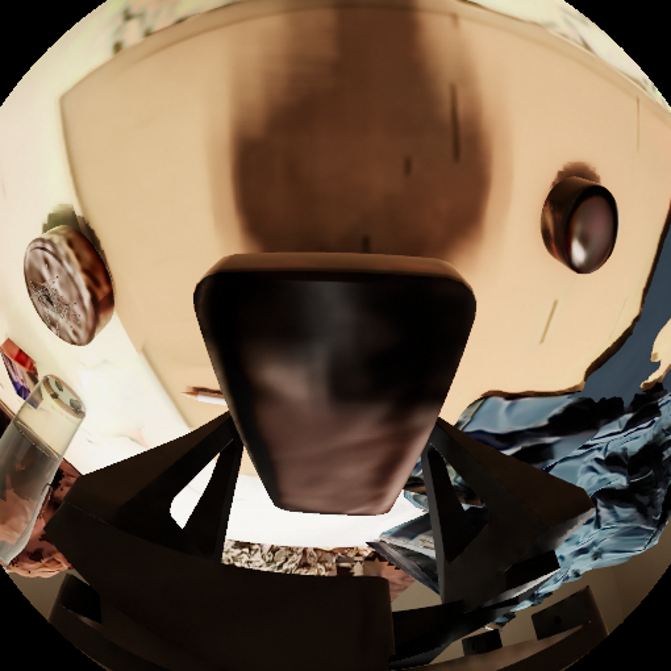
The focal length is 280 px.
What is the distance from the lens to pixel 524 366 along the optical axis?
0.182 m

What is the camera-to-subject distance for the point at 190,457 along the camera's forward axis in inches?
2.59

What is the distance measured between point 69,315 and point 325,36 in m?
0.205

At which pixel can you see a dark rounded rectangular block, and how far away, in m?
[305, 386], 0.084 m

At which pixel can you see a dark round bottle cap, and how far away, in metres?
(588,212), 0.091 metres

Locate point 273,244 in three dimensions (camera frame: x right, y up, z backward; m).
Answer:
(-0.031, 0.045, -0.130)

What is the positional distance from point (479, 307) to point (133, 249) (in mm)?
207

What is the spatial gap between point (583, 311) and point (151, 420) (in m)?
0.392

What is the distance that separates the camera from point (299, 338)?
0.073 metres

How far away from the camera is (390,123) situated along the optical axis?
0.313ft

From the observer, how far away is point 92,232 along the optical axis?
0.384 ft

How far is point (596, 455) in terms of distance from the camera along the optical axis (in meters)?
0.238

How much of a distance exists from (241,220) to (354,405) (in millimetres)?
100

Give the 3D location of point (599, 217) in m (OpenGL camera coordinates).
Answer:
(0.139, 0.062, -0.091)

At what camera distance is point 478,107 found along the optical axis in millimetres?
86

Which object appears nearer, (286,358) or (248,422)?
(286,358)

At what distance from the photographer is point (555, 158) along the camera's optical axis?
9.4cm

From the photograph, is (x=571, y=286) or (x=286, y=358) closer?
(x=286, y=358)

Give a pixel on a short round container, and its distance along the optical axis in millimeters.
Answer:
(61, 284), 108 millimeters
